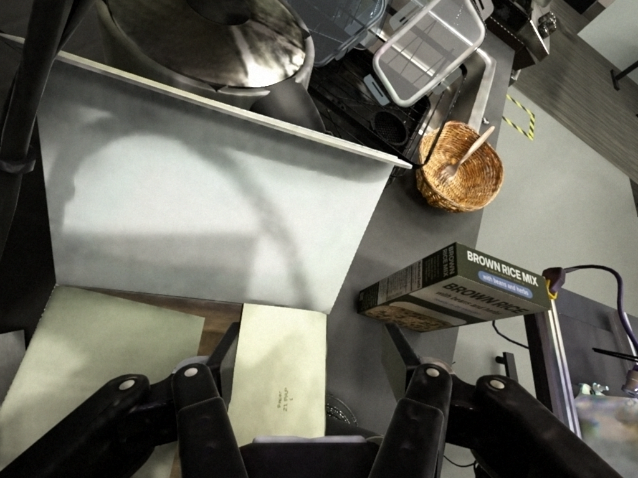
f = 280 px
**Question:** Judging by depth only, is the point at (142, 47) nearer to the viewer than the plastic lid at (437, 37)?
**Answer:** Yes.

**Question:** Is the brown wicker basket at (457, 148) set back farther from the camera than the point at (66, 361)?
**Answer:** Yes.

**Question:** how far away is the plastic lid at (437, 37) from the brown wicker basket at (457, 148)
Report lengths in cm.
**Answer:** Around 20.7cm.

